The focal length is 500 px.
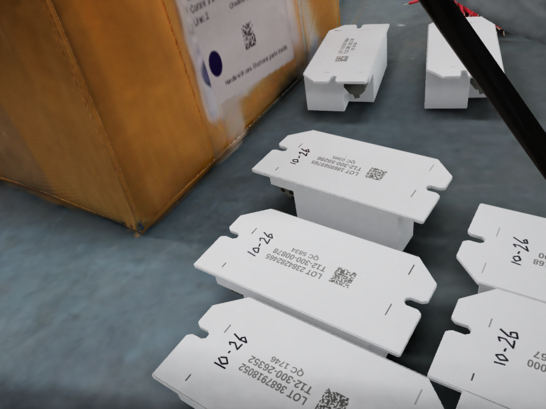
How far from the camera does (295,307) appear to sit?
16.8 cm

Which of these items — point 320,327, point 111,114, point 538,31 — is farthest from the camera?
point 111,114

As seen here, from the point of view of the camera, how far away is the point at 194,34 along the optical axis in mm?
249

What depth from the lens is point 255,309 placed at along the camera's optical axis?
0.170 meters

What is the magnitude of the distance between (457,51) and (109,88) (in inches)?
6.51

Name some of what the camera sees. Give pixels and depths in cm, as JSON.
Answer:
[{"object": "loose white box", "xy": [359, 75], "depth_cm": 28.8}]

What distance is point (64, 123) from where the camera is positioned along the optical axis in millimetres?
223

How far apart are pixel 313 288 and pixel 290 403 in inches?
1.67

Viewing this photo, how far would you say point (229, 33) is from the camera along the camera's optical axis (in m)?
0.272

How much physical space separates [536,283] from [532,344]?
0.079 feet

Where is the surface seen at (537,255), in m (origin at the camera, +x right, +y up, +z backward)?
(0.089, -0.017, -0.170)

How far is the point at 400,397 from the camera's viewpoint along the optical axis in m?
0.139

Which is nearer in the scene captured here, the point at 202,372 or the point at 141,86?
the point at 202,372

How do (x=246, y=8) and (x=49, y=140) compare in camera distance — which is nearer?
(x=49, y=140)

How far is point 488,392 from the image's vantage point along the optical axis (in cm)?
13.7

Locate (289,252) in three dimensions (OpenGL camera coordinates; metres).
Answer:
(0.006, -0.018, -0.188)

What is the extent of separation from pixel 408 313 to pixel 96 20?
0.532ft

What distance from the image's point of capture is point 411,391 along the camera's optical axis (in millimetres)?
140
